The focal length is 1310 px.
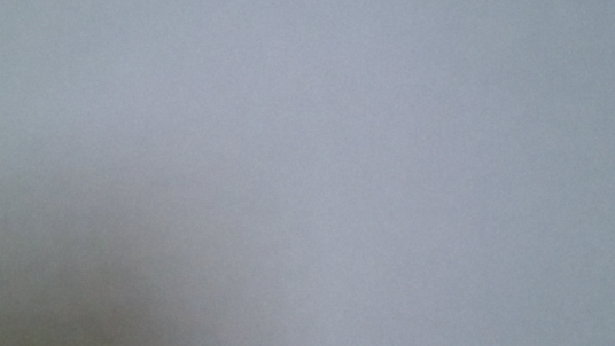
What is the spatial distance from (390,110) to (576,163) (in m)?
0.022

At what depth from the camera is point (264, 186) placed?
0.511 feet

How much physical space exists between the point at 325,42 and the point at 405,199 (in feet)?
0.072

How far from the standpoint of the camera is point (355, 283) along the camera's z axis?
0.492ft

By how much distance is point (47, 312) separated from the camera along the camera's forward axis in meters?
0.160

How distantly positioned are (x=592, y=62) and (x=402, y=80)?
0.022 m

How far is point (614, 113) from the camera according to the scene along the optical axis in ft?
0.482

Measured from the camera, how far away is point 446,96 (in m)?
0.152

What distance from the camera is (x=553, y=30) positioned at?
151 millimetres

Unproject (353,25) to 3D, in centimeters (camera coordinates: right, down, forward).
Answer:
(0.6, -1.8, 15.8)

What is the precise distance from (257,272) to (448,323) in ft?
0.076

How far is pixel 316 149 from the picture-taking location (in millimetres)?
155

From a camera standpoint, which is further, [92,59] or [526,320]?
[92,59]

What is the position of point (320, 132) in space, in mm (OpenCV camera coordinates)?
(2, -5, 156)

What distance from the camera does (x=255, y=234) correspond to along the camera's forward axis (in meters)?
0.155

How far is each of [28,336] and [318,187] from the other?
41 millimetres

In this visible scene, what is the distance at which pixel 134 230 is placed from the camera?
159mm

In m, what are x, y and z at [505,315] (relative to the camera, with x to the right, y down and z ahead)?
(0.022, 0.016, 0.145)
